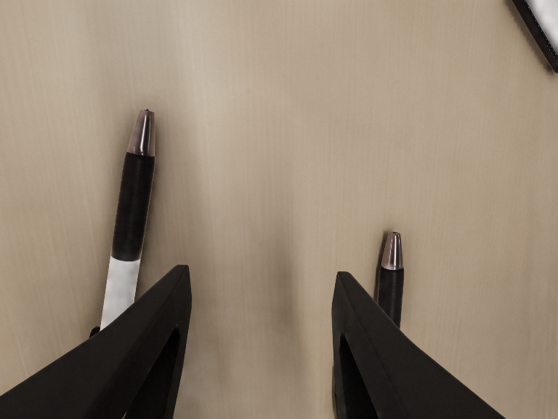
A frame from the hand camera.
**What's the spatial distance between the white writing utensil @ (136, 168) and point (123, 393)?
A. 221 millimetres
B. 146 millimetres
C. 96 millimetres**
C. 96 millimetres

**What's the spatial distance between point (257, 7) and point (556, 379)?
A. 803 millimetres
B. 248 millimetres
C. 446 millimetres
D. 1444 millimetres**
B. 248 millimetres

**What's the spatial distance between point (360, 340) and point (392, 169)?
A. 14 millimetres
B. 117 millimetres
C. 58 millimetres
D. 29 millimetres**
B. 117 millimetres

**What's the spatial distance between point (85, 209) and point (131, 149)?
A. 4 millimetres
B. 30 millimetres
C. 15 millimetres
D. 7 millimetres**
B. 30 millimetres

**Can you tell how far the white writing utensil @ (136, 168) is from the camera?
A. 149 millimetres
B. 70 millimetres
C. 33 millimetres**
A. 149 millimetres

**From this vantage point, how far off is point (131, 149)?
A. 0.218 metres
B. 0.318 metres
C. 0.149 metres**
C. 0.149 metres

